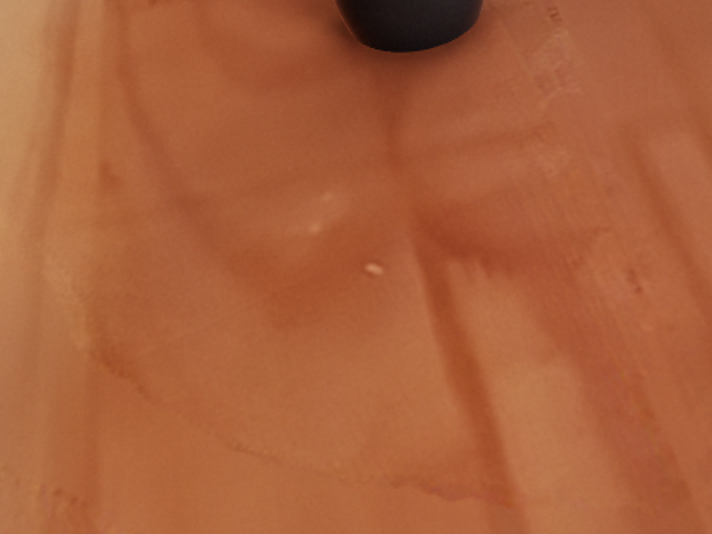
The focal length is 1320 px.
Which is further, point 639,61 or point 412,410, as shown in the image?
point 639,61

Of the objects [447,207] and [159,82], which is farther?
[159,82]

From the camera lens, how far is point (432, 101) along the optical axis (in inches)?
11.68

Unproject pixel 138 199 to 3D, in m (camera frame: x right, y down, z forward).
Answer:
(-0.047, -0.015, 0.290)

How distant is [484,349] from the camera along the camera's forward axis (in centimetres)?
24.0

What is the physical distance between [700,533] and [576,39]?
0.138m

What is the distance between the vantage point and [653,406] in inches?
8.80

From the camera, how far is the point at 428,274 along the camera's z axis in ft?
0.842

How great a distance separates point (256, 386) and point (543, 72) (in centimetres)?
10.5

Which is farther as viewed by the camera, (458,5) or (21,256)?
(458,5)

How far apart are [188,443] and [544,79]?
11.9 cm

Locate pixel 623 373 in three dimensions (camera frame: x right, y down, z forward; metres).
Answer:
(0.047, 0.019, 0.230)

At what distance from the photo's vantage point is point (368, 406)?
0.235m

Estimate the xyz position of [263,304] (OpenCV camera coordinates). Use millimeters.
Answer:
(-18, 7, 259)

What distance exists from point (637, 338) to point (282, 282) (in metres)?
0.071

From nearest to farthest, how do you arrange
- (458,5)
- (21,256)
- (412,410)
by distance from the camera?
1. (412,410)
2. (21,256)
3. (458,5)

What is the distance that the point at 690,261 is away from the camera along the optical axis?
0.247m

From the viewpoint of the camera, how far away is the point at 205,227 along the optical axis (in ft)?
0.914

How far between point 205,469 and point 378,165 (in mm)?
83

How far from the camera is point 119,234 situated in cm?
28.2

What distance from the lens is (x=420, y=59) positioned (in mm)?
309

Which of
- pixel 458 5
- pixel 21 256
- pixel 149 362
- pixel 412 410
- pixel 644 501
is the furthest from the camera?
pixel 458 5
